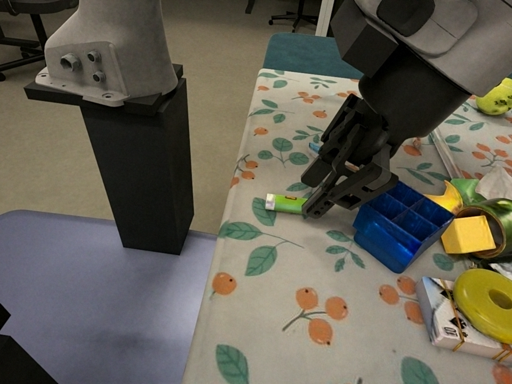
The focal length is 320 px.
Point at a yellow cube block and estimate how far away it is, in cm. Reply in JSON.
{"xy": [466, 235], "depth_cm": 31.3}
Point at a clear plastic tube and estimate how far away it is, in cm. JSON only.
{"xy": [451, 164], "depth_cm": 44.9}
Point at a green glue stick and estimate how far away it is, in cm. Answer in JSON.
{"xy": [293, 206], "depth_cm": 35.3}
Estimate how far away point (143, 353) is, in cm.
59.8
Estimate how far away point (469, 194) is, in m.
0.399
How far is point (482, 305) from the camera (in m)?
0.258
